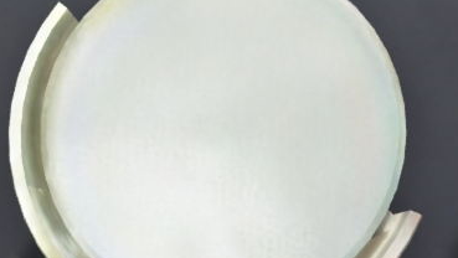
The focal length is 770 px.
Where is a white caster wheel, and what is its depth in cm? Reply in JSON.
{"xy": [268, 191], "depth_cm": 8.7}
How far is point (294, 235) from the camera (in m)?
0.086
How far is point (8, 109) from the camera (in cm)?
12.7
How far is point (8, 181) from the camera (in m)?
0.125
